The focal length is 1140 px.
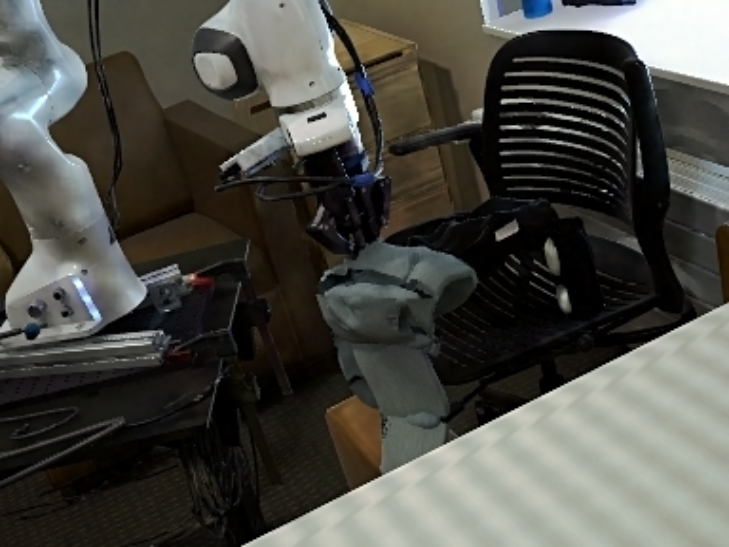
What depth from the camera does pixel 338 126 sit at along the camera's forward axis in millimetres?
1189

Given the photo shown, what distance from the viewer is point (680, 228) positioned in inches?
81.63

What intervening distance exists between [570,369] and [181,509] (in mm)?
971

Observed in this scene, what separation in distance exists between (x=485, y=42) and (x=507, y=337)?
1.034 meters

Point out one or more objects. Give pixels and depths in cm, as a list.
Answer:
- black cloth [543, 232]: 189.9 cm
- chair [540, 325]: 205.1 cm

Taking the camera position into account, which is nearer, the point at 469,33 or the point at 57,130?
the point at 469,33

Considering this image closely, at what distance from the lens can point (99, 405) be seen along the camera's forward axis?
1.593 metres

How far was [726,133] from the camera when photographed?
2.060 m

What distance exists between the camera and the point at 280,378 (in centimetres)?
193.1

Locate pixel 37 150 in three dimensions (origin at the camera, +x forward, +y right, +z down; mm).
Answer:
(1546, -440, -165)

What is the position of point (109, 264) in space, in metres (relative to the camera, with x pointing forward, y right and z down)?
(1.660, -0.369, -0.012)

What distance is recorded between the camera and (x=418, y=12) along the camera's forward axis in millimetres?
3096

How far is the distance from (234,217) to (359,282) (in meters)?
1.636

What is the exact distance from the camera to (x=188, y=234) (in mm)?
3000

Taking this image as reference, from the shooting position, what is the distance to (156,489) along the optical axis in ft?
8.971

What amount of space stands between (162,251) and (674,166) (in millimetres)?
1344

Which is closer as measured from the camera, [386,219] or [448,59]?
[386,219]

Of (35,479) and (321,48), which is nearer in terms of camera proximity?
(321,48)
